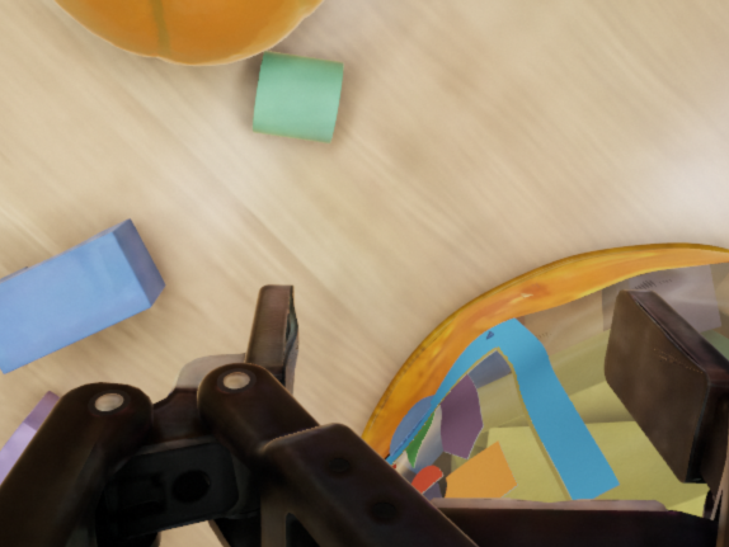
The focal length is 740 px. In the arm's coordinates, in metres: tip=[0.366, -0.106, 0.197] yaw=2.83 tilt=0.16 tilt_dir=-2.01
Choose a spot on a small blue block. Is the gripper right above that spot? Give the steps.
Small blue block: pixel (108, 279)
Going straight down, the gripper lands at: (365, 197)
Error right in the image ~ -0.114 m
Error up in the image ~ -0.030 m
Image right, in the arm's axes = (cos(yaw), sin(yaw)) = (cos(2.83), sin(2.83)) = (-0.952, 0.307)
Image up, in the arm's axes = (-sin(yaw), cos(yaw)) = (-0.307, -0.952)
Move = error right * image right + error up * image up = -0.114 * (-0.952, 0.307) + (-0.030) * (-0.307, -0.952) = (0.118, -0.006) m
Target = tip + move = (0.366, -0.106) + (0.118, -0.006) = (0.484, -0.112) m
Distance to move = sqrt(0.118**2 + (-0.006)**2) = 0.118 m
Lined up (within 0.02 m)? 0.118 >= 0.02, so no
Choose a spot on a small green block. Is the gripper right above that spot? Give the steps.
Small green block: pixel (314, 86)
Going straight down, the gripper lands at: (365, 197)
Error right in the image ~ -0.025 m
Error up in the image ~ 0.051 m
Image right, in the arm's axes = (cos(yaw), sin(yaw)) = (cos(2.83), sin(2.83)) = (-0.952, 0.307)
Image up, in the arm's axes = (-sin(yaw), cos(yaw)) = (-0.307, -0.952)
Move = error right * image right + error up * image up = -0.025 * (-0.952, 0.307) + 0.051 * (-0.307, -0.952) = (0.008, -0.056) m
Target = tip + move = (0.366, -0.106) + (0.008, -0.056) = (0.374, -0.162) m
Distance to move = sqrt(0.008**2 + (-0.056)**2) = 0.057 m
Lined up (within 0.02 m)? 0.057 >= 0.02, so no
